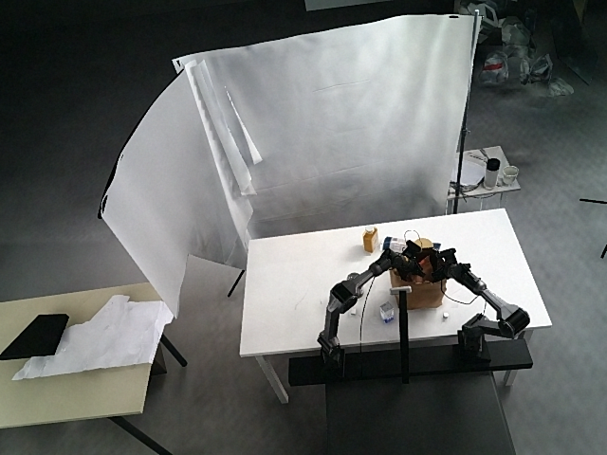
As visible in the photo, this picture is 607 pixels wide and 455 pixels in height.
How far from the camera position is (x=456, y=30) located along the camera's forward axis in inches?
81.65

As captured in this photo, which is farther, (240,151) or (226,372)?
(226,372)

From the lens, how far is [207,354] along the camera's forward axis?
3.085 meters

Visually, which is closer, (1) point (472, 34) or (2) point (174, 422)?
(1) point (472, 34)

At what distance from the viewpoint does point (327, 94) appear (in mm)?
2367

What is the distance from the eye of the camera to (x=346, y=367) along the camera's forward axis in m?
2.098

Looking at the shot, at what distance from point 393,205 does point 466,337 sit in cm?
115.8

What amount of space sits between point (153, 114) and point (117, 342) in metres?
1.165

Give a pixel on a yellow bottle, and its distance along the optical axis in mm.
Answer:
[367, 243], 2393 mm

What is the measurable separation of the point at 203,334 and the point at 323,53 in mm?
1991

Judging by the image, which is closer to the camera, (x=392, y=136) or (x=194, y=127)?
(x=194, y=127)

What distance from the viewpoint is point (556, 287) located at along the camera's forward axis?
295.5cm

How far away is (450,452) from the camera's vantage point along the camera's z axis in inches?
72.04

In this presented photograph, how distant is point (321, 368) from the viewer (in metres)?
2.082

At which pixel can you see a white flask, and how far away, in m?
(490, 171), 2.690 m

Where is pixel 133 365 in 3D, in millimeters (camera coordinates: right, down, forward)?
(-824, 668, 2265)

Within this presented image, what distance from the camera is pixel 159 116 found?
2.039 m

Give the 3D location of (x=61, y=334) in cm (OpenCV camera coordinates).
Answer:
(-126.8, 55.8, 244.7)

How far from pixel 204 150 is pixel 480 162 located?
5.607 feet
